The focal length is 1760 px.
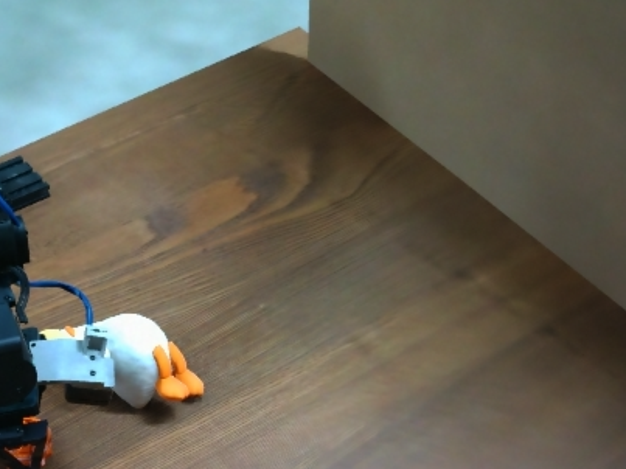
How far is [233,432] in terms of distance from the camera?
171.2 cm

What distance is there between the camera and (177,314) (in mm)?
1827

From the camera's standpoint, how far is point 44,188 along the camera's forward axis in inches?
76.31

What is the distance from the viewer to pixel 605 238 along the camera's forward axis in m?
1.851

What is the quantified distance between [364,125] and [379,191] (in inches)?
4.73

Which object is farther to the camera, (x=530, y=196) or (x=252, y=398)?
(x=530, y=196)

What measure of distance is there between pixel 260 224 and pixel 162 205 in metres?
0.111

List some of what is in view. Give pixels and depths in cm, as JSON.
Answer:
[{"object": "white duck toy", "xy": [148, 357], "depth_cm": 169.4}]

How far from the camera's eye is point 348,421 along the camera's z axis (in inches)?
68.15

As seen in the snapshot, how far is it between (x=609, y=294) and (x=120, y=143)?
58.2 cm

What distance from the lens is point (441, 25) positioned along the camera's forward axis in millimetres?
1927

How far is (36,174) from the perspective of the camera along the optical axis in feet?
6.402

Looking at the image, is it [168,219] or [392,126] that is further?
[392,126]

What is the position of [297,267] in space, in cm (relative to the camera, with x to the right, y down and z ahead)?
(-1.7, 3.6, 189.0)

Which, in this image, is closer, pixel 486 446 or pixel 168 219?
pixel 486 446

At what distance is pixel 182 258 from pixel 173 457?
278mm

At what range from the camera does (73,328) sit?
1751 millimetres

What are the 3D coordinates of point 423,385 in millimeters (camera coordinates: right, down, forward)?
(111, 152, 1772)
